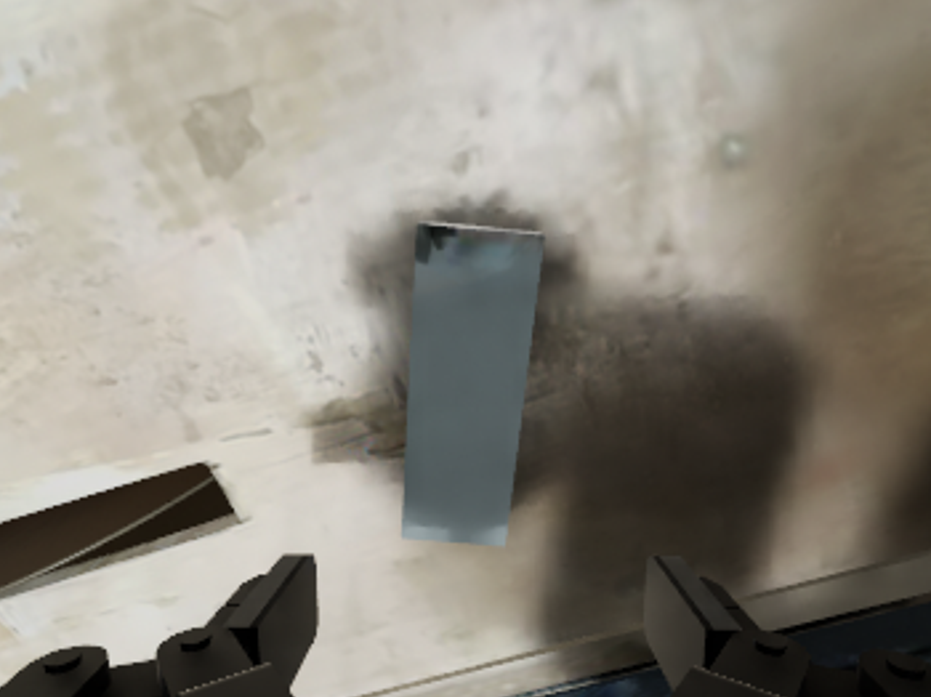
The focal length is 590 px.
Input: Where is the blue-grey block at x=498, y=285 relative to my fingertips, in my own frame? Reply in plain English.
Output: To get to the blue-grey block: 0.7 centimetres to the right, 7.9 centimetres up and 10.6 centimetres forward.
